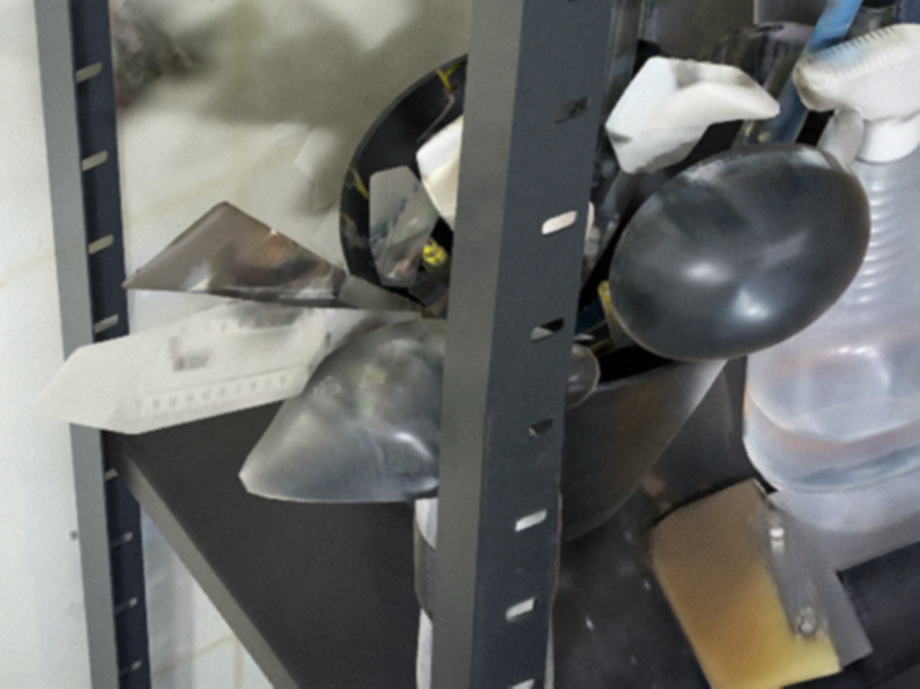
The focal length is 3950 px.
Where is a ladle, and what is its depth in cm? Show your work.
Position in the image: (751, 273)
Edge pixels: (615, 314), (865, 189)
Span in the image = √((865 − 615)² + (314 − 189)²) = 280 px
True span ≈ 9.7 cm
Distance from the camera = focal length × true span ÷ span in the image = 3950 × 9.7 ÷ 280 = 136.8 cm
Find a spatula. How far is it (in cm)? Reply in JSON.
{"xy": [254, 260], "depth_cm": 128.2}
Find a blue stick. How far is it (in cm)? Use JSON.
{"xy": [838, 15], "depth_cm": 141.1}
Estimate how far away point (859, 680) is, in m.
1.515
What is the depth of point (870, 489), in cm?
156.2
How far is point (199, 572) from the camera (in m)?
1.554
